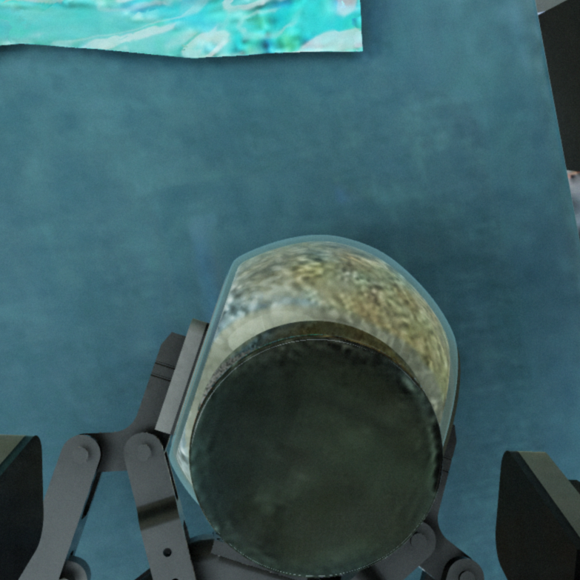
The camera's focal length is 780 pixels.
pixel 365,548 camera depth: 8 inches.
which farther pixel 326,390 vs pixel 108,35: Pixel 108,35.
lens-to-pixel 329,540 distance: 8 inches.
range to pixel 254,455: 8 inches.
proximity winner pixel 380,553 vs pixel 197,44: Pixel 380,553.
